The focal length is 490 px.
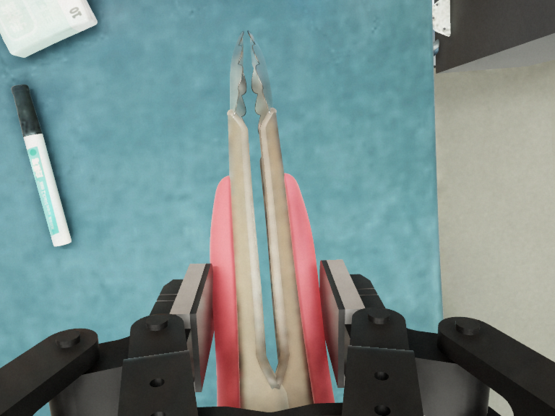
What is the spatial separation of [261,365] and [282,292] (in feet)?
0.08

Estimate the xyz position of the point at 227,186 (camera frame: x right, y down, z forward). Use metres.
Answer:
(-0.018, -0.008, 0.177)

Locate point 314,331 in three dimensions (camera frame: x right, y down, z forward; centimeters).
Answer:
(1.1, 3.5, 14.1)

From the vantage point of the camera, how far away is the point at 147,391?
81 mm

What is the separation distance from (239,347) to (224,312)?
0.49 inches

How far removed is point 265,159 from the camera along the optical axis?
7.26 inches

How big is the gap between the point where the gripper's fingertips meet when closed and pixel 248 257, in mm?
14

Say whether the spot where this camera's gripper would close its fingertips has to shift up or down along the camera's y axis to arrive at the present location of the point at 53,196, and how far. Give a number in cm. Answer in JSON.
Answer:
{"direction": "up", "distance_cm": 3.8}

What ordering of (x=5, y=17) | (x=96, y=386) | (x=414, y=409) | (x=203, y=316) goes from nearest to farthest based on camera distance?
(x=414, y=409) < (x=96, y=386) < (x=203, y=316) < (x=5, y=17)

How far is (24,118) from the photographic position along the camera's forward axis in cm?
42.7

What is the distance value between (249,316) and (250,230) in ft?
0.10

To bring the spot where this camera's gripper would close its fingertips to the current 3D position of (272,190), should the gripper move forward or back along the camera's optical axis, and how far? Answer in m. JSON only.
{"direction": "forward", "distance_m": 0.022}

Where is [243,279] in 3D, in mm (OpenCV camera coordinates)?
(-11, 22, 151)

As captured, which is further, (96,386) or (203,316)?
(203,316)

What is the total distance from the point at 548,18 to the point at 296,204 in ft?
1.31

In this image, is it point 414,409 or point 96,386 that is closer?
point 414,409

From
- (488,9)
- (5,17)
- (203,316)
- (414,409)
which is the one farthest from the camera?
(488,9)

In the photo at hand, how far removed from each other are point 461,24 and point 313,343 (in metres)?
0.62

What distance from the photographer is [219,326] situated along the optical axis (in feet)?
0.47

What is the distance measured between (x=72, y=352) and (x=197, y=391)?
0.04 m

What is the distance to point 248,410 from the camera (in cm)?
8.6

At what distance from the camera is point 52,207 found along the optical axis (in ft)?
1.44

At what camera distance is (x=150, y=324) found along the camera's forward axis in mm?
110

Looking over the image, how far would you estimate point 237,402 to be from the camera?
0.13 metres

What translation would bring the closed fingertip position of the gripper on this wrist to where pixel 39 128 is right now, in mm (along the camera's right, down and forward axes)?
(-208, -99, 281)

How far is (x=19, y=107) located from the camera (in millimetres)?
426

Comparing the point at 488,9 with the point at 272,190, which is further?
the point at 488,9
